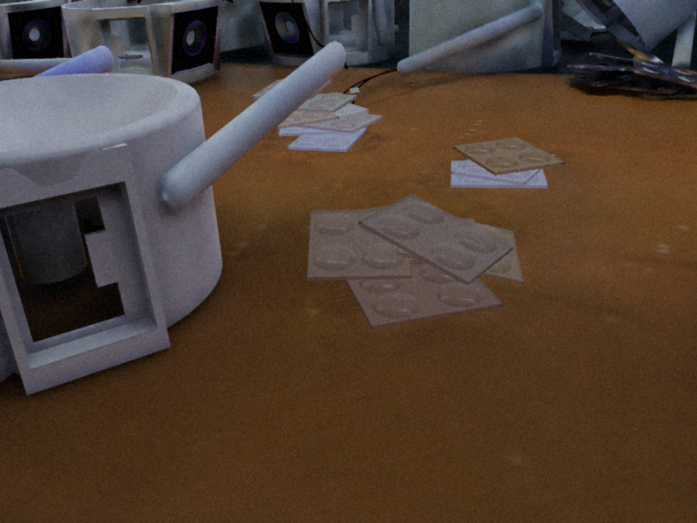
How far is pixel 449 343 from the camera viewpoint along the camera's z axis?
163 mm

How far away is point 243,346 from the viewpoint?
0.543 ft

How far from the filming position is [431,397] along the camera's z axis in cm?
14.5

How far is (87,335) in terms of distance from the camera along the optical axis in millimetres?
160

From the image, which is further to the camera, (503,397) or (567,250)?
(567,250)

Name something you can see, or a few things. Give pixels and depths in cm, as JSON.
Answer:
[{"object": "white plastic housing", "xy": [162, 216], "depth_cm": 16.3}, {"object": "thin square sheet", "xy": [488, 154], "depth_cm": 26.2}, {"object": "translucent plate", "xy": [463, 256], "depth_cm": 18.0}]

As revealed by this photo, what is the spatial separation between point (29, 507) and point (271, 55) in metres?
0.445

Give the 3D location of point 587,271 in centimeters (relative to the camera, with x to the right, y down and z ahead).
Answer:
(6.7, 0.3, 19.3)

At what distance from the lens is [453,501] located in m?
0.119

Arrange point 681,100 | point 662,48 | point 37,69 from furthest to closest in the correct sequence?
1. point 662,48
2. point 37,69
3. point 681,100

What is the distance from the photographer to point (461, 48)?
0.417 m

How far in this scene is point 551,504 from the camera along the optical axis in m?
0.118

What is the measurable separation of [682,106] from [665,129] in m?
0.045

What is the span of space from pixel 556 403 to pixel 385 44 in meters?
0.400

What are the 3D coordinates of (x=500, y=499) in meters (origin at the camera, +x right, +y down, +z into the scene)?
(0.026, 0.042, 0.119)

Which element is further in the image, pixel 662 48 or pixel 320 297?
pixel 662 48

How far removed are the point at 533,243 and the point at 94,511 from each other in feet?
0.480

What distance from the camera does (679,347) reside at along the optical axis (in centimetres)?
15.9
